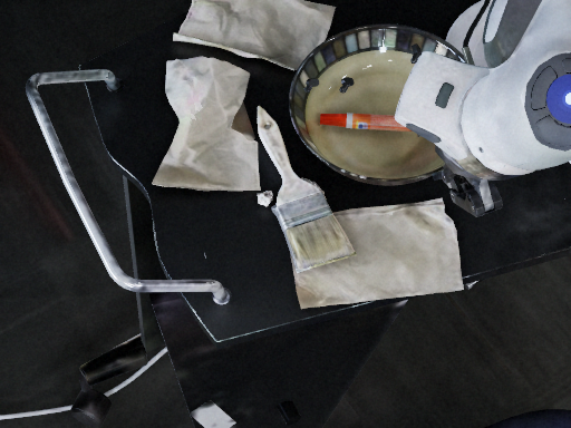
[request] Tell me the distance between the camera and the paint brush at x=311, y=223. Report lengths in m.
[reply] 1.49
[request] So is the beige cloth at x=219, y=140 further from the camera than 2 metres, would you say? (yes/no)
[reply] no
[request] Can you tell how far the orange marker at x=371, y=122 is from the camera? Report lengths in m.
[reply] 1.54
[request] Point x=454, y=78 and point x=419, y=302: which one is nearer to the camera?
[reply] point x=454, y=78
[request] Point x=127, y=324 is it farther from camera than point x=293, y=307? (yes/no)
[reply] yes
[request] If I'm looking through this camera, how far away is point x=96, y=300? Report lengths in m.
[reply] 2.28
[request] Are the camera and point x=558, y=159 less than 2 metres apart? (yes/no)
[reply] yes
